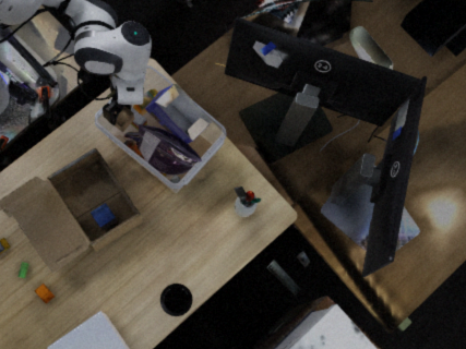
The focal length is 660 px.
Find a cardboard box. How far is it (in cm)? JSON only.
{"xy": [93, 184], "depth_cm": 195.1}
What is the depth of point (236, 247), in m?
1.971
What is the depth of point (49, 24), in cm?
211.2
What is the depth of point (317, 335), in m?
1.822
